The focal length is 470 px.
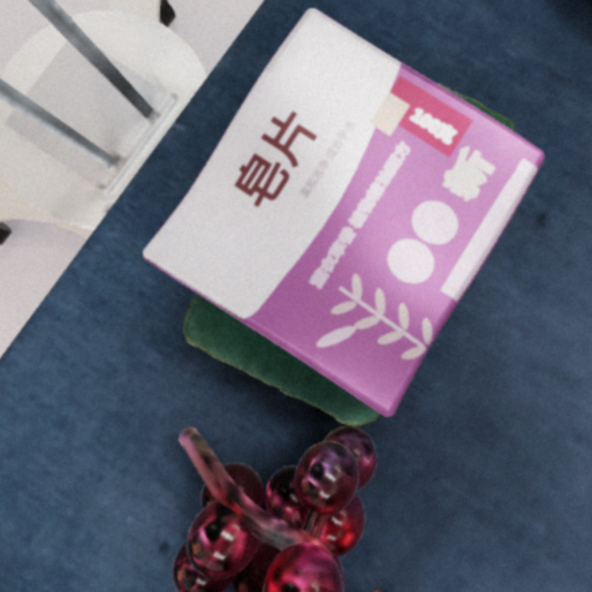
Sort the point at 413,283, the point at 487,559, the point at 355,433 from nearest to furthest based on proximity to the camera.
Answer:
the point at 413,283
the point at 355,433
the point at 487,559

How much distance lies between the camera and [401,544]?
165mm

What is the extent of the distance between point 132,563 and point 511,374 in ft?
0.49

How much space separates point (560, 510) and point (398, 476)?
58mm

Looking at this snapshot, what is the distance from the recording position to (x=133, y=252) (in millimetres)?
178

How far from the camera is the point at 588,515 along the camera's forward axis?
0.524 ft

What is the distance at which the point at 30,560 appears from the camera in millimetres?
177

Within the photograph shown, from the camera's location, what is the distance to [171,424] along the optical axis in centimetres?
17.4

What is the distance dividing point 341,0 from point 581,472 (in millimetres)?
196

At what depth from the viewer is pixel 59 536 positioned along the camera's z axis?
177 mm

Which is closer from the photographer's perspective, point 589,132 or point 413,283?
point 413,283

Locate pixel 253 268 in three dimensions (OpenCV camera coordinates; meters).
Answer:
(-0.009, -0.006, 0.102)

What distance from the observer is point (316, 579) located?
0.11m

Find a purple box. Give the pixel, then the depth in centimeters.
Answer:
(339, 201), 10.1 centimeters

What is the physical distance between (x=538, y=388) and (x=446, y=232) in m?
0.10

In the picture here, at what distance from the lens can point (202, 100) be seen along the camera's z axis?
177mm

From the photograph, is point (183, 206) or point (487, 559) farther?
point (487, 559)

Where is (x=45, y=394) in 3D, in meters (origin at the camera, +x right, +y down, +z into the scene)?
(-0.088, 0.035, 0.179)
